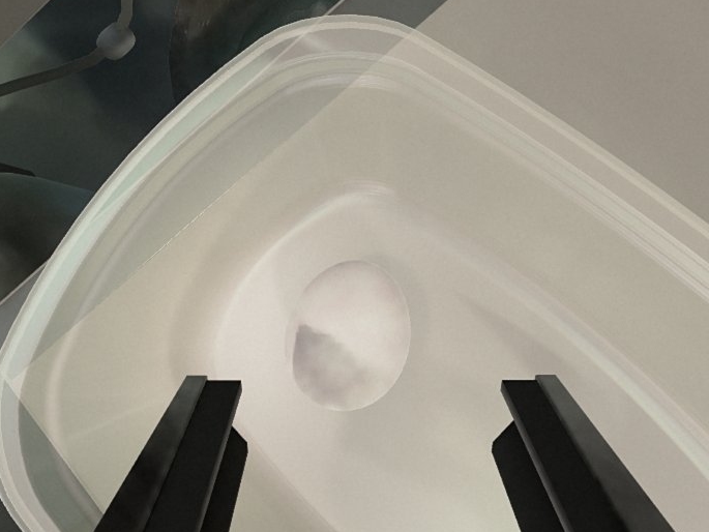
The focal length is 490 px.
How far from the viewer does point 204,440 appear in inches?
3.52

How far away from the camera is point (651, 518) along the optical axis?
75 millimetres

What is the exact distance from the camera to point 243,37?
0.609 m

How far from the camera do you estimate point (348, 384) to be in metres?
0.148

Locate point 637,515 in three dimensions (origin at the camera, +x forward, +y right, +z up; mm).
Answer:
(76, 42, -38)

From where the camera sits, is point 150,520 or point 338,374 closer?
point 150,520

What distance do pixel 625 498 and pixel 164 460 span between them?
0.075m

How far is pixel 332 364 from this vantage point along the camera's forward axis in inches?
5.78

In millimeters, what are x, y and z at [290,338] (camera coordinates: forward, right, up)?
(156, -20, -23)

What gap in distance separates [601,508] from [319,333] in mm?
88

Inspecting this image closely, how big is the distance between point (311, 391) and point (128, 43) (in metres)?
0.663

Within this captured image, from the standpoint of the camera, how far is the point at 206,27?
585mm

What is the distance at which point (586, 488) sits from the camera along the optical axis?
0.266 ft

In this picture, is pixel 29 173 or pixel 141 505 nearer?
pixel 141 505

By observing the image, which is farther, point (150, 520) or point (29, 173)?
point (29, 173)

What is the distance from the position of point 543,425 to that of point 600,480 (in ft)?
0.046

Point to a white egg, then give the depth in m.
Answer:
(354, 368), 0.147 m

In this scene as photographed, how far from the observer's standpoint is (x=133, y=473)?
0.266ft
